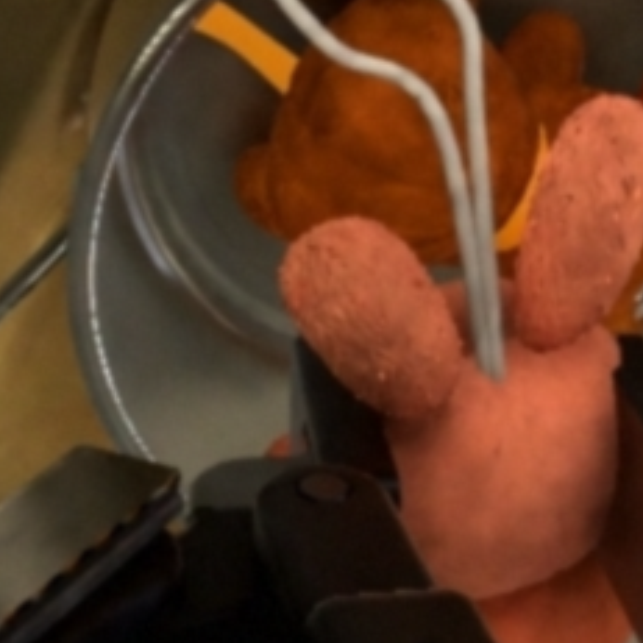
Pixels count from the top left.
> Please report the distance between the lens and point (232, 221). Use a full sentence.
The camera is separated from point (232, 221) by 10.5 inches.
> Please report the distance between the lens and point (199, 293). Use a full sentence.
The camera is separated from point (199, 293) by 10.7 inches.
> Please report the distance between the lens and point (29, 57). Use a full sentence.
The camera is separated from point (29, 57) by 9.8 inches.
